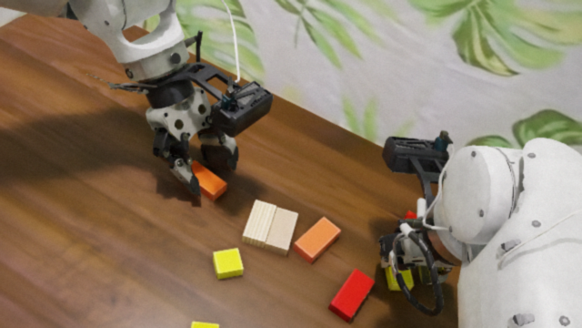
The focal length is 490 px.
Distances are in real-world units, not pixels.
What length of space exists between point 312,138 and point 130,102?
0.928 feet

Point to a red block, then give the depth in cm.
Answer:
(346, 307), 56.1 cm

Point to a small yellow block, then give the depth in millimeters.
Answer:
[228,265], 571 millimeters

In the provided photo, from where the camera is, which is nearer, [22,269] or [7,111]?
[22,269]

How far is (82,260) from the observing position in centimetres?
56.0

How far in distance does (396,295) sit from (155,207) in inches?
12.71

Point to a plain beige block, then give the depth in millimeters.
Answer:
(281, 236), 610 millimeters

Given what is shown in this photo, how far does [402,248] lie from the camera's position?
20.18 inches

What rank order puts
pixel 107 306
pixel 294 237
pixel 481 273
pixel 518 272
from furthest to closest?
pixel 294 237
pixel 107 306
pixel 481 273
pixel 518 272

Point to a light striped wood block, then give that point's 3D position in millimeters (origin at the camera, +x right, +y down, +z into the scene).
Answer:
(256, 218), at (-43, 69, 622)

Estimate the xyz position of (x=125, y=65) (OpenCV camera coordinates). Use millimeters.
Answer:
(-186, -111, 548)

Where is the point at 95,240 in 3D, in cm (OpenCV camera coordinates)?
(-23.2, 9.1, 57.9)

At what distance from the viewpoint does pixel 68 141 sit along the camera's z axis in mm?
672

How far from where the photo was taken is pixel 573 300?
266 millimetres

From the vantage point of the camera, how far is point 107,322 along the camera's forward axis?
519 mm

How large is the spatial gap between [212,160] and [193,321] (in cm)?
21.6

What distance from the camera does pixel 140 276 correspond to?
0.559 m

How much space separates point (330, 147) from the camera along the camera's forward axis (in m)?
0.751

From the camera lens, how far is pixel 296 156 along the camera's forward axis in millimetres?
726

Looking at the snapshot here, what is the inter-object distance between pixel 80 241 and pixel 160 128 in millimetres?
163

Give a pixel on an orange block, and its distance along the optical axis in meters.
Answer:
(312,238), 0.616 meters

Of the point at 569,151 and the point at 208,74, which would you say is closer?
the point at 569,151
